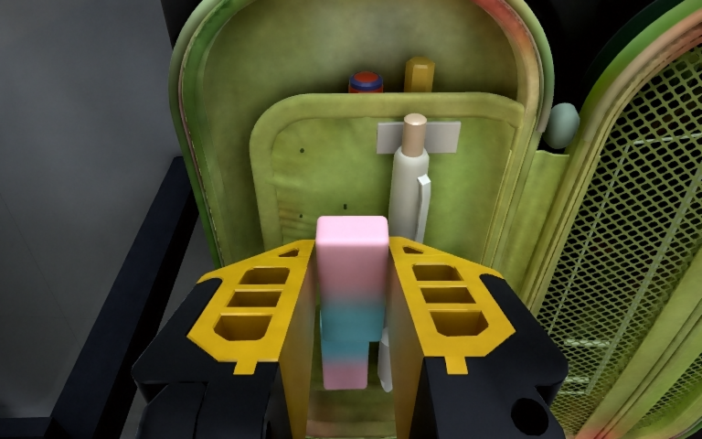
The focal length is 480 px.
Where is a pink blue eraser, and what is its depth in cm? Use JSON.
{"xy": [347, 248], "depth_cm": 12.6}
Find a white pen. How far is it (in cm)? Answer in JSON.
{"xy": [407, 190], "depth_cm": 14.3}
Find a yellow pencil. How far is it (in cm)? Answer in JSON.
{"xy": [415, 75], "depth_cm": 13.6}
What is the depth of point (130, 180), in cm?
70.0
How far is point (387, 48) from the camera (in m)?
0.14
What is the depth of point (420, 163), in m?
0.14
